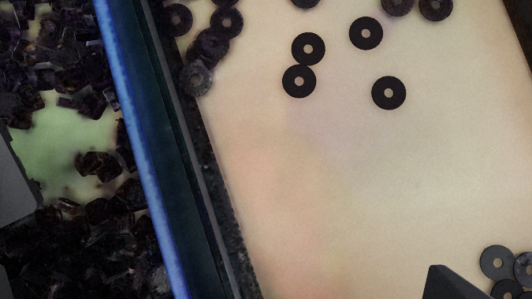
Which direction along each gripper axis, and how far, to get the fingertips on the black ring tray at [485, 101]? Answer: right: 21.2 centimetres / down: 9.9 centimetres / forward: 30.8 centimetres
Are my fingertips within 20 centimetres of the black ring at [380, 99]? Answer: no
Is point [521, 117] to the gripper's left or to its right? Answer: right
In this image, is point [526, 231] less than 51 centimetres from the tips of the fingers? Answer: yes
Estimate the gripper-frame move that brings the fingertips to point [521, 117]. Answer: right: 24.1 centimetres / down: 11.1 centimetres / forward: 30.0 centimetres
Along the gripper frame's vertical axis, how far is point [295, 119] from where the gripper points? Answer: down: 11.3 centimetres
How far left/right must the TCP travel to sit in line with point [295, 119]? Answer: right: 5.0 centimetres
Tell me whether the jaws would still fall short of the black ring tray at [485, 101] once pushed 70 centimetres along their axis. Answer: no
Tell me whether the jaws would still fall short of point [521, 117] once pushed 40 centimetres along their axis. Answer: no
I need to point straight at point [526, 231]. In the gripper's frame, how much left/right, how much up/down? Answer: right: 24.1 centimetres / down: 19.1 centimetres
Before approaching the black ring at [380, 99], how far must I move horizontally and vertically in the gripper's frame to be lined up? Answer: right: 12.2 centimetres / down: 9.6 centimetres
